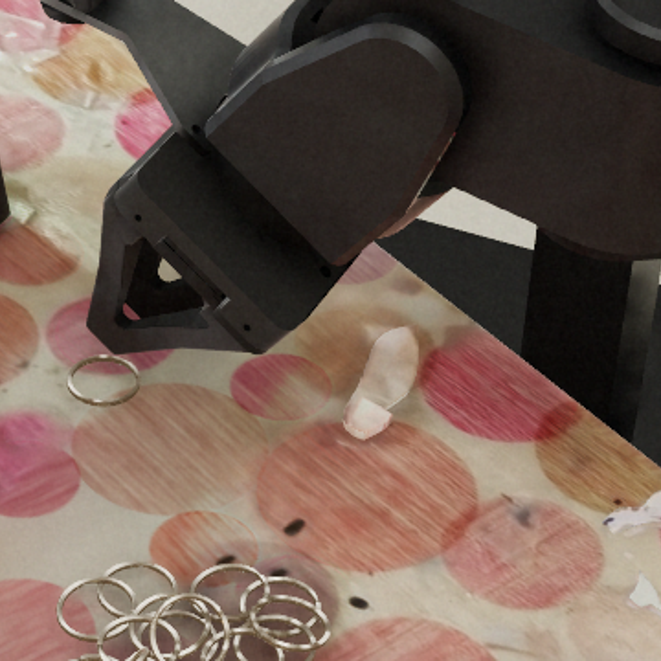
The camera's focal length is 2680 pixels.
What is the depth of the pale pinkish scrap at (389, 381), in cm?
89.3
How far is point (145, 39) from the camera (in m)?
0.796
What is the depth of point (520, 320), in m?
1.718
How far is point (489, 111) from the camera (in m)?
0.722
